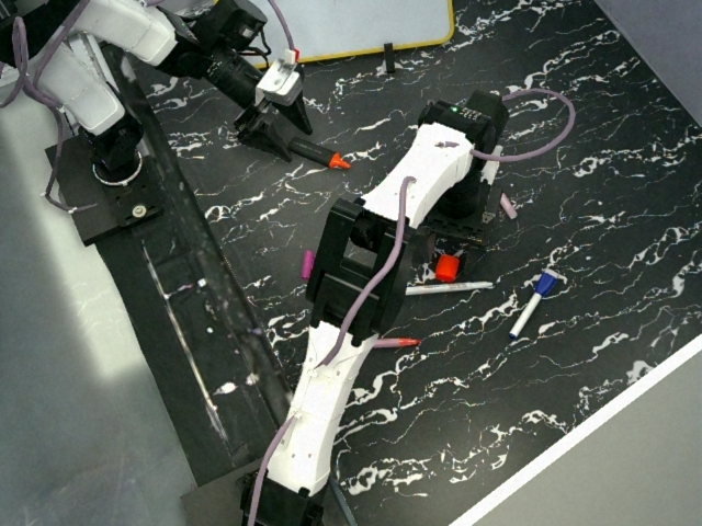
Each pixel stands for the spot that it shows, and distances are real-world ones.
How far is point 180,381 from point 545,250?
1.743ft

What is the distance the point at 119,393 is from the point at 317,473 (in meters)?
0.38

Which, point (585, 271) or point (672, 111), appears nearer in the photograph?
point (585, 271)

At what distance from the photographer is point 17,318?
1484 millimetres

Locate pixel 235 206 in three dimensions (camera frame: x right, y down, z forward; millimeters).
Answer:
(-168, -82, 1542)

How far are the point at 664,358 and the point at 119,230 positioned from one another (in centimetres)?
77.8

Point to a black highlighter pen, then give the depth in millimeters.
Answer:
[308,149], 1561 millimeters

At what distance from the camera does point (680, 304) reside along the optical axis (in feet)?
4.65

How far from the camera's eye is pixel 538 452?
1.34m

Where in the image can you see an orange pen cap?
(449, 265)

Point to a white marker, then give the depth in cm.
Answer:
[518, 327], 140.8 cm

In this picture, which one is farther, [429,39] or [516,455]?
[429,39]

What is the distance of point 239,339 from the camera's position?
4.755 ft

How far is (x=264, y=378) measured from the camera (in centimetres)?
142.0

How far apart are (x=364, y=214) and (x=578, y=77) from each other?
0.65 meters

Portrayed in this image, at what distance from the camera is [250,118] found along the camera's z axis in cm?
152.7

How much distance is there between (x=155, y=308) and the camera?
4.834ft

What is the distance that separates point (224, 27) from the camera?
142.4cm

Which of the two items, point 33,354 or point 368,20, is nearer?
point 33,354

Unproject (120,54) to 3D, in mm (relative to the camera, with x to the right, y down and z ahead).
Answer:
(-370, -335, 1700)

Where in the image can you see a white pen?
(439, 289)
